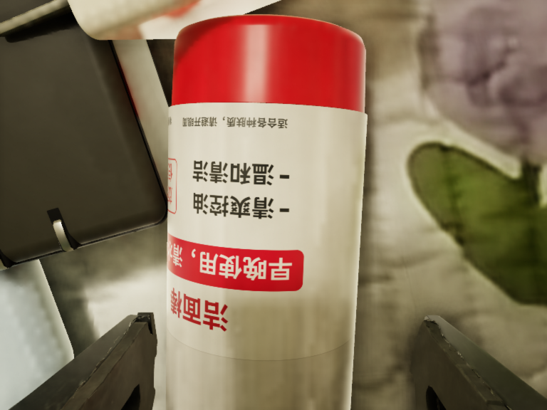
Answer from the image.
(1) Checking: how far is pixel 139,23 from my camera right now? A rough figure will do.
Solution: 0.07 m
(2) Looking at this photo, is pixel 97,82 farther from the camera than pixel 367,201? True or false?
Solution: False
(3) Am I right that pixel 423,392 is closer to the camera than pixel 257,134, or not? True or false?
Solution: False
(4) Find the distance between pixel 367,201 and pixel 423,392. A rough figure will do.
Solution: 0.04 m
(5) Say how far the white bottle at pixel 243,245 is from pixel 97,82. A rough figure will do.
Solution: 0.04 m
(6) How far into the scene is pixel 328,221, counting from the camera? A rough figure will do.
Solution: 0.07 m
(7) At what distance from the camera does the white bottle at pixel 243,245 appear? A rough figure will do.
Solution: 0.07 m
